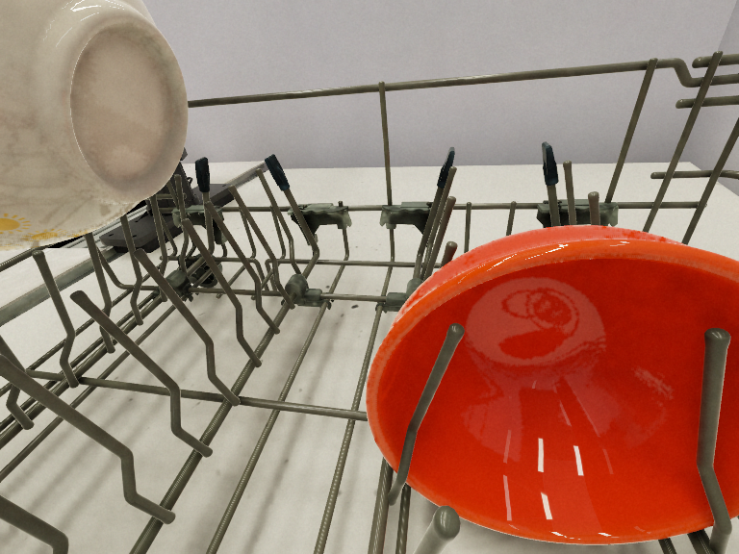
Question: What margin of depth does the grey wire dish rack at (180, 281) have over the spot at pixel (60, 415) in m? Roughly is fine.
Answer: approximately 0.15 m

Question: What margin of depth does the spot at pixel (212, 83) have over the spot at pixel (697, 254) in m? Roughly is fine.
Answer: approximately 0.61 m

Question: What margin of depth does the spot at pixel (303, 199) have over the spot at pixel (191, 365) in m? Roughly is fine.
Answer: approximately 0.27 m

Question: Give me the depth of the spot at pixel (445, 138). Use m. Roughly is fine.
Answer: approximately 0.61 m

Question: Could you estimate how far the spot at pixel (711, 334) is from the camera in m? Roughly is fine.
Answer: approximately 0.07 m

Question: Could you work out the distance between the spot at pixel (711, 334) and the grey wire dish rack at (180, 281) in m? Roughly is fine.
Answer: approximately 0.29 m

